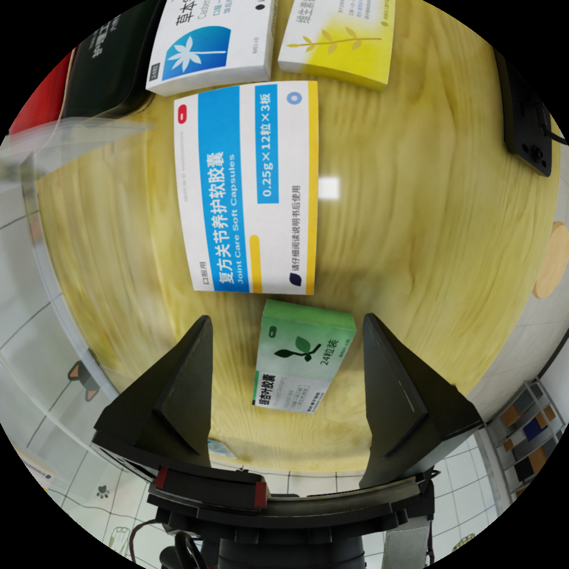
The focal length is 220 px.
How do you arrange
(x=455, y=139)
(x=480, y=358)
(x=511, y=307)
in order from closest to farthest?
(x=455, y=139), (x=511, y=307), (x=480, y=358)

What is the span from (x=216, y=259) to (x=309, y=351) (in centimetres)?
9.3

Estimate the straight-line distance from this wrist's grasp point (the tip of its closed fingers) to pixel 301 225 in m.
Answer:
0.060

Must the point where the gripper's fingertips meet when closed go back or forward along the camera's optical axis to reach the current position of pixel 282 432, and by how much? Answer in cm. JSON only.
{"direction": "forward", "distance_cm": 15.4}

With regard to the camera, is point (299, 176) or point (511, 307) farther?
point (511, 307)

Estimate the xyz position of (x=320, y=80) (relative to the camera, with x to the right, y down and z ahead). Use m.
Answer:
(0.022, -0.122, 0.088)

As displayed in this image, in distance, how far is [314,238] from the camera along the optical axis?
0.117 m

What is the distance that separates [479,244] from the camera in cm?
12.3

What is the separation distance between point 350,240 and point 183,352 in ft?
0.384

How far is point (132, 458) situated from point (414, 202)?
0.608ft

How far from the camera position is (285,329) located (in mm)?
149

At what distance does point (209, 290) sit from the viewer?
0.139 meters

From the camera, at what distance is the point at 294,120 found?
0.289ft

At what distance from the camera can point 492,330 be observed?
0.161 metres

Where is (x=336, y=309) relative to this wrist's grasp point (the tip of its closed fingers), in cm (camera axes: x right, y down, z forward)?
(3.7, -0.9, 4.2)

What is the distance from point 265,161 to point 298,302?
101 millimetres

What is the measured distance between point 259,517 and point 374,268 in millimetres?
149

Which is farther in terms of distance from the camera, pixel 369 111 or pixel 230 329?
pixel 230 329

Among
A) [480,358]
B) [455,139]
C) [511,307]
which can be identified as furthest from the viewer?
[480,358]

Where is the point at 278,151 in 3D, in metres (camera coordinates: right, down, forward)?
(-0.003, -0.067, 0.097)

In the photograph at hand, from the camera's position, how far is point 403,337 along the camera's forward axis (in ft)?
0.560

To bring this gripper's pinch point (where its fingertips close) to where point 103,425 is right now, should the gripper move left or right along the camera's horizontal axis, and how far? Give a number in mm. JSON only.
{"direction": "left", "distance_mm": 66}

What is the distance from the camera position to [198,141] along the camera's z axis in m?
0.095

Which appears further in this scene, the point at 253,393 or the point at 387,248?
the point at 253,393

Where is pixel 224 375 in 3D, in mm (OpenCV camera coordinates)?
(-64, 98, 215)

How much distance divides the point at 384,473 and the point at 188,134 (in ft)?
0.678

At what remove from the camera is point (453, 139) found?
92 millimetres
